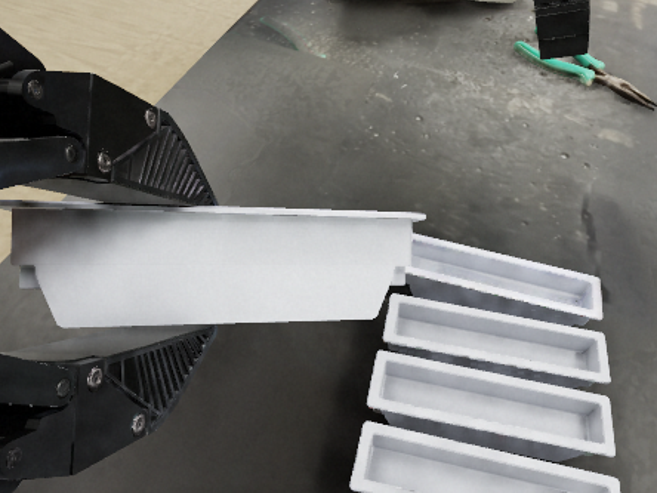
1. Test: the housing seen at (228, 268) width greater than 0.6 inches? (Y/N)
Y.
2. Work out how long the housing seen at (228, 268) is.
4.9 inches.
3. I want to know how far the green handled pliers seen at (595, 70) is from the housing seen at (228, 268).
20.9 inches.
